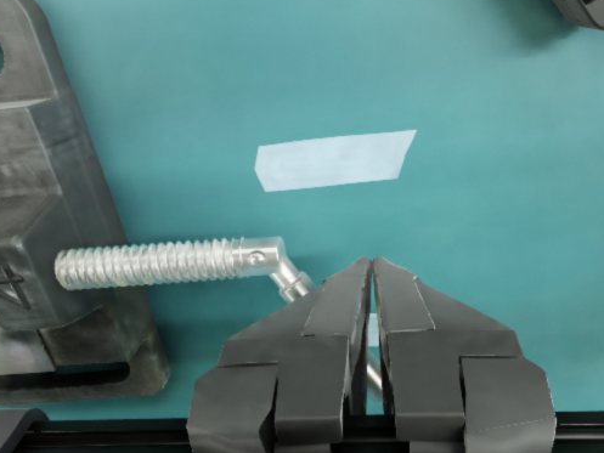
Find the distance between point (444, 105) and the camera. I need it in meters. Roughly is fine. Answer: Estimated at 0.18 m.
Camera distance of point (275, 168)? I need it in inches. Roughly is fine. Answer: Depth: 8 in.
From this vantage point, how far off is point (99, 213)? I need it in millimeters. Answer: About 196 mm from the camera.
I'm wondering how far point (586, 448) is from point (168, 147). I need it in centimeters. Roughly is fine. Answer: Roughly 17 cm.
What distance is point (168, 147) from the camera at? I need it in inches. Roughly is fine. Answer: I'd say 8 in.
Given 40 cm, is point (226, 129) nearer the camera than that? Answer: yes
